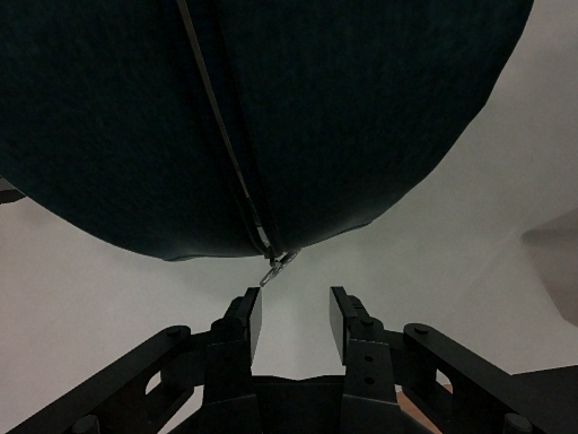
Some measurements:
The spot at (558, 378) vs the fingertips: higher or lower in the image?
lower
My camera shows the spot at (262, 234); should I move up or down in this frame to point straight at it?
up
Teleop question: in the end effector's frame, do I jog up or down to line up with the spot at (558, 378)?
down
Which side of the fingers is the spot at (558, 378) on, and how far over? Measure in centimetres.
34.3 right
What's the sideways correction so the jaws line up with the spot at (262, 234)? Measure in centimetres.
2.3 left
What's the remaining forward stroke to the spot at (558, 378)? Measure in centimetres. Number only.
19.4
